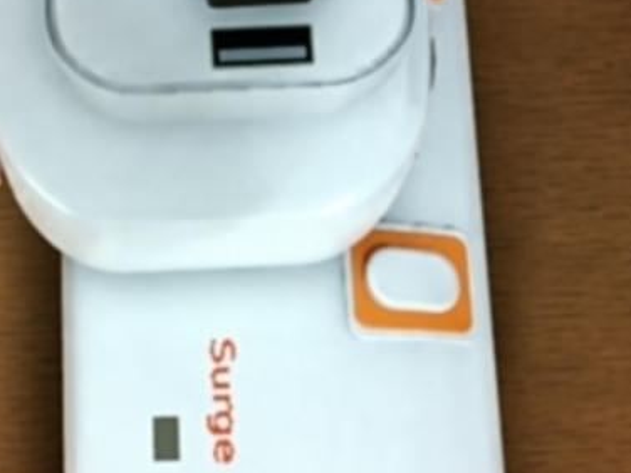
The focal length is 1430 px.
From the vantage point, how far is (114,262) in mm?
196

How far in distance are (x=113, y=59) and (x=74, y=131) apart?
0.035 feet

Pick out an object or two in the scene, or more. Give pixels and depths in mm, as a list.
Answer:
- white charger adapter (148, 170): 181 mm

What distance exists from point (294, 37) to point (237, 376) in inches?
1.96

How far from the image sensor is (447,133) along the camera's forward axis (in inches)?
8.72

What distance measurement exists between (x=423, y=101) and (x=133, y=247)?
0.04 m

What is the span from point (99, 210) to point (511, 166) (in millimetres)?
88

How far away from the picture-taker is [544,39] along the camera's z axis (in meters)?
0.25

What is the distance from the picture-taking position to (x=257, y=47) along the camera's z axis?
0.18 metres

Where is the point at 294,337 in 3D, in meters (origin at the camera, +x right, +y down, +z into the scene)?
(-0.003, 0.014, 0.203)

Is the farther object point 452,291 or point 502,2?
point 502,2

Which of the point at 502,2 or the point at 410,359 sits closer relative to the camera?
the point at 410,359

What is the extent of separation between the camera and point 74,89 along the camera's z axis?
7.16 inches

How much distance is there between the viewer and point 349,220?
0.19 metres

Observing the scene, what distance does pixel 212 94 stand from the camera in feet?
0.59

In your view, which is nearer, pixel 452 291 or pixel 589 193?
pixel 452 291

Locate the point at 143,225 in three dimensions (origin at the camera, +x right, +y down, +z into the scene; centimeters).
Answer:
(-2.2, -0.1, 18.2)

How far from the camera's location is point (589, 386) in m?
0.24
